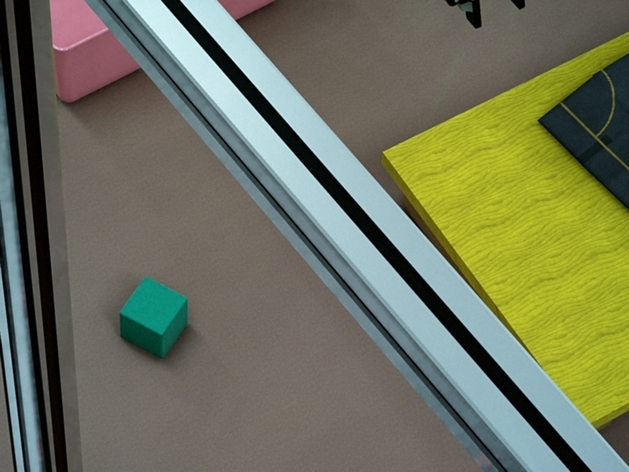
distance from camera to the spot at pixel (67, 312) = 173 centimetres
the spot at pixel (319, 42) range from camera = 265 centimetres
Distance (the spot at pixel (471, 173), the green cube at (167, 309)) = 34 centimetres
depth of the green cube at (167, 309) = 241 centimetres
